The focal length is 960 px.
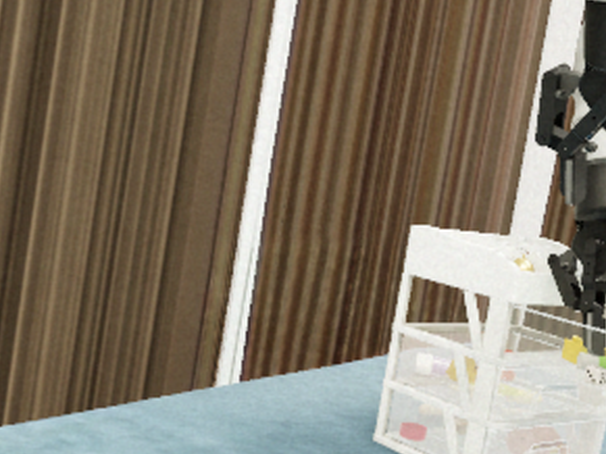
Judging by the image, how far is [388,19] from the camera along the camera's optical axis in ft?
5.213

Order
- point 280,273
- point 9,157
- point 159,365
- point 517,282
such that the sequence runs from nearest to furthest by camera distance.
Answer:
point 517,282, point 9,157, point 159,365, point 280,273

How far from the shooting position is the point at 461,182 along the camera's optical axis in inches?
66.44

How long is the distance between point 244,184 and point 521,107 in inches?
21.29

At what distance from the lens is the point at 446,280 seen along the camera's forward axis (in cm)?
98.4

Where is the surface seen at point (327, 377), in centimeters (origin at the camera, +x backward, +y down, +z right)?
(-130.1, 20.4, 3.4)

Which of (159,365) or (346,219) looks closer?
(159,365)

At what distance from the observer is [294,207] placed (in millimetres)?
1571

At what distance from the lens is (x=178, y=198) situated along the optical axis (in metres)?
1.450

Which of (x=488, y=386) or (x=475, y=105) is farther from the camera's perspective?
(x=475, y=105)

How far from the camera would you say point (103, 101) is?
4.422 feet

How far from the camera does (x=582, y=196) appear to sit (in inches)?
28.96

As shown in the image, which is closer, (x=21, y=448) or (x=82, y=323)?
(x=21, y=448)

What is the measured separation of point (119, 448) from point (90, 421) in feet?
0.253

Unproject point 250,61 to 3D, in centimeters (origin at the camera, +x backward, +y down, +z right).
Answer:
(-148.9, -25.5, -8.0)

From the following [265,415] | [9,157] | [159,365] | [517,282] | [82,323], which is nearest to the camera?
[517,282]

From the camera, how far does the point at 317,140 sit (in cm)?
157.0

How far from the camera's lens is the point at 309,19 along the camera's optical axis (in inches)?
60.48

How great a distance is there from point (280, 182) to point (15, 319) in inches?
18.39

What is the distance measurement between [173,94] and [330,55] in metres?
0.286

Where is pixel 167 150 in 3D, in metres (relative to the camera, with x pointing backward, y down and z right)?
(-1.424, -0.112, -0.198)

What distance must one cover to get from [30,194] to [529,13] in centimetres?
92.2

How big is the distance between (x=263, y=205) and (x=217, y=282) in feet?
0.468
